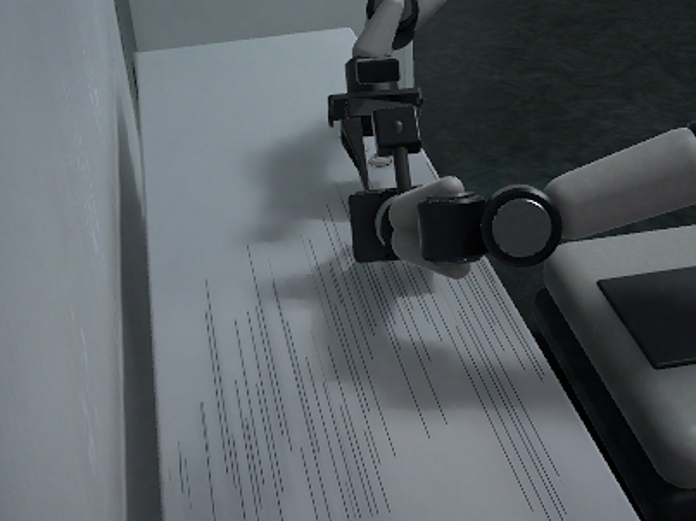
farther of the surface at (607, 320) and the surface at (679, 459):
the surface at (607, 320)
the surface at (607, 80)–the surface at (560, 104) distance:
0.18 m
depth of the surface at (607, 80):
2.51 m
line length the surface at (679, 459) to the surface at (607, 320):
0.25 m
which farther the surface at (569, 366) or the surface at (684, 64):
the surface at (684, 64)
farther object (the surface at (560, 104) | the surface at (356, 119)):
the surface at (560, 104)
